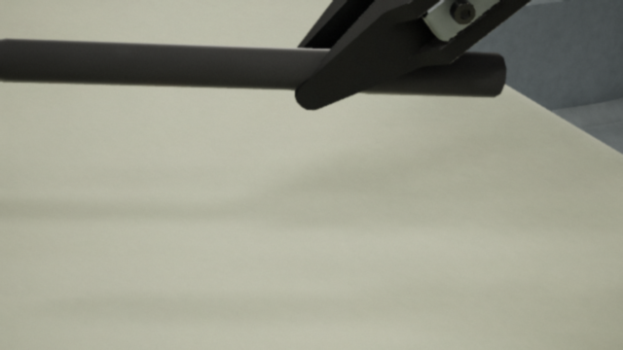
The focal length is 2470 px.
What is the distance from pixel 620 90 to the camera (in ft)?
4.36

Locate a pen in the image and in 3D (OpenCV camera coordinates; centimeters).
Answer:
(123,55), at (-4.3, -2.8, 57.0)

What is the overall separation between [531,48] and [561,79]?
0.03 m

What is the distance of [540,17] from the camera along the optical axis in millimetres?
1271

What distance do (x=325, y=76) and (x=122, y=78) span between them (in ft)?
0.16

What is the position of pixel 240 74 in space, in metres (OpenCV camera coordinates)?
(-0.017, -0.024, 0.580)

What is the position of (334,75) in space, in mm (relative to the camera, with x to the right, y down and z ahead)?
(5, -24, 585)

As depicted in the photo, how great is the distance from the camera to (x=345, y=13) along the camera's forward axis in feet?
1.96

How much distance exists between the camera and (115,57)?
56.9cm

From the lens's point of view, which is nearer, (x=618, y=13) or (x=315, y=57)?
(x=315, y=57)

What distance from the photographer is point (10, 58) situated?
560 mm

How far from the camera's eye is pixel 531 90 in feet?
4.21

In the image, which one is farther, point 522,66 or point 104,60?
point 522,66

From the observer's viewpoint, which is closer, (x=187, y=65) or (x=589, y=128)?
(x=187, y=65)

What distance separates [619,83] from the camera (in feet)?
4.35

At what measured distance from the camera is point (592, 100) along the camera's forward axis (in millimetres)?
1316

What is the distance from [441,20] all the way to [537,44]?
2.310 ft
